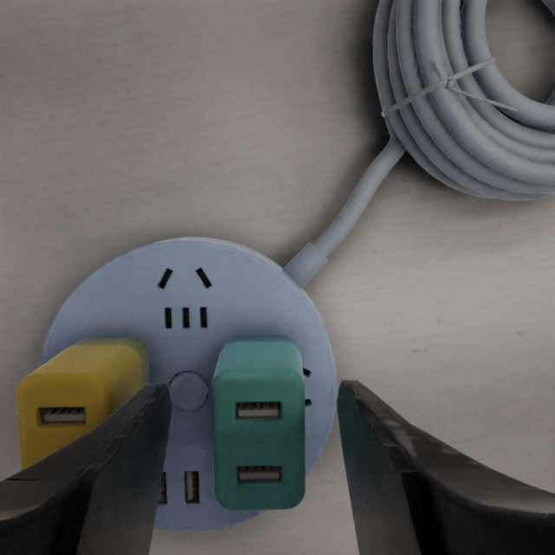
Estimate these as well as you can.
Tell me the distance between the camera and point 401,463. Use cm. A rough figure will do.
9

Tell me if the teal plug at 240,384 is beyond 7.3 cm from the camera. Reply YES or NO.
YES

depth from camera for point 382,332
Use cm. A rough figure will do.
21

Looking at this photo, what's the depth of point 23,88 (cm)? A rough figure will do.
20

Give me the depth of point 395,153. Use cm. A rough figure will do.
19

